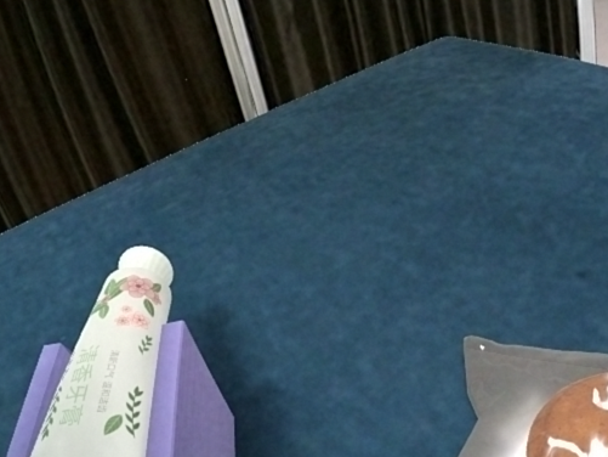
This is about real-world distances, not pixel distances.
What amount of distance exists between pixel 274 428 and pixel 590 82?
17.02 inches

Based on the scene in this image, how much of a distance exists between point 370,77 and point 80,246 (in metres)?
0.371

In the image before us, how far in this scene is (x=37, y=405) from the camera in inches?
7.89

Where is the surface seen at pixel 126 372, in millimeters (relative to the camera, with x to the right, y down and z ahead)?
(-69, 58, 205)

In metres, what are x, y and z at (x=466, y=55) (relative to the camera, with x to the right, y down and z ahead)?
(0.193, -0.199, 0.604)

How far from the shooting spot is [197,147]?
56.1 centimetres

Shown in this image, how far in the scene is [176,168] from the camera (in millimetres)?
531

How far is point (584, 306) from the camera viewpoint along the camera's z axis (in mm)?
266

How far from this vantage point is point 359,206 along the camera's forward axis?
40.1 cm

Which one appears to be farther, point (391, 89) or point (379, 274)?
point (391, 89)

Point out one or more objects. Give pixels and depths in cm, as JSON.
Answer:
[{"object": "brown snack", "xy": [589, 449], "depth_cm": 17.5}]

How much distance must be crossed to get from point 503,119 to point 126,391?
38.6 cm

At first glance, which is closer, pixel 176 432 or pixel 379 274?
pixel 176 432

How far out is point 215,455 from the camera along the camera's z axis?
0.218 metres

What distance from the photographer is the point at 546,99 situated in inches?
18.36

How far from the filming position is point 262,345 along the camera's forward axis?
1.008ft

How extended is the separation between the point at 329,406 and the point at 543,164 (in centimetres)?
24.4

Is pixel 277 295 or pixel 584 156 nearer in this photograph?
pixel 277 295
